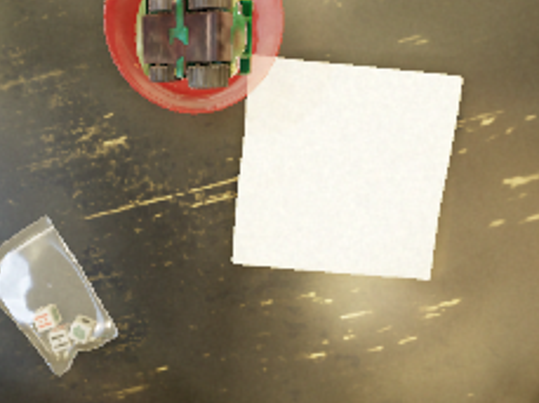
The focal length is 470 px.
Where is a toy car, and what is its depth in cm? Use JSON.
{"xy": [180, 43], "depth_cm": 32.3}
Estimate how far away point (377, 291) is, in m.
0.41
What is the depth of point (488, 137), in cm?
38.1
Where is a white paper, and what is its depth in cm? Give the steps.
Position in the image: (314, 159)
Edge pixels: (335, 273), (356, 66)
Apparent size = sqrt((356 - 335)^2 + (273 - 66)^2) = 208 px
Real size: about 16.6 cm
Distance = focal length * real size / apparent size = 470 * 16.6 / 208 = 37.5 cm
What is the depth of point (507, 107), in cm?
37.7
